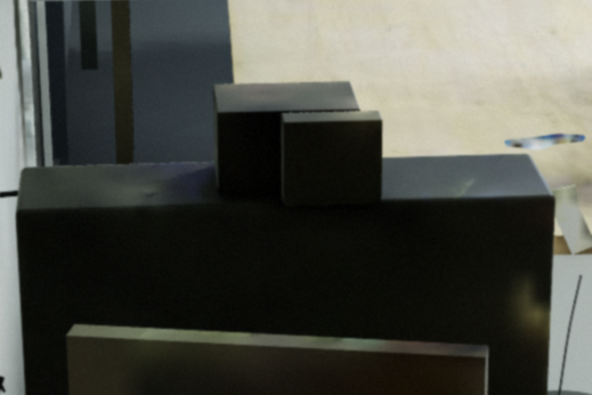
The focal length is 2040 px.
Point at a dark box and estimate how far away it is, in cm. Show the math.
Location: (309, 151)
Edge pixels: (281, 159), (381, 157)
Apparent size = √((381 − 281)² + (159 − 157)²) = 100 px
Physical size ≈ 9.4 cm
Distance from the camera = focal length × physical size / apparent size = 2040 × 9.4 / 100 = 191.8 cm
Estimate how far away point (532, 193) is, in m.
1.967
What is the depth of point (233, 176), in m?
1.944
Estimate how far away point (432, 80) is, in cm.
309.5
